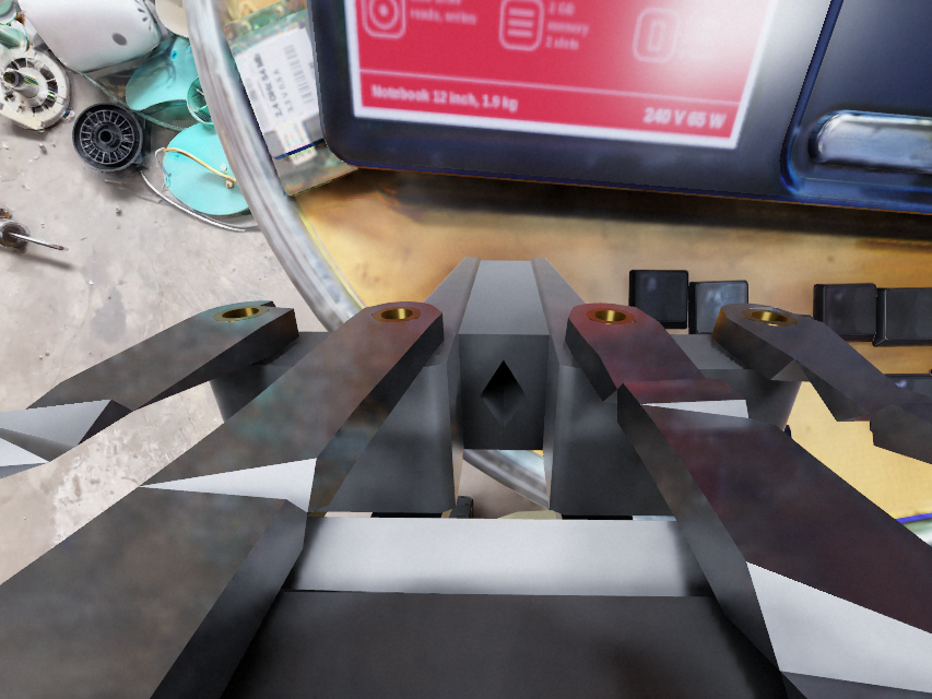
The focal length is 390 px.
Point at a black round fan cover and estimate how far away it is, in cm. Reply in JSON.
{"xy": [101, 137], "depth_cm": 63.0}
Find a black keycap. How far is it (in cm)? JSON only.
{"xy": [903, 321], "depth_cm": 11.4}
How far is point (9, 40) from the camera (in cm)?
62.3
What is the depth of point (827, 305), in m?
0.114
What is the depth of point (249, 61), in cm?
10.5
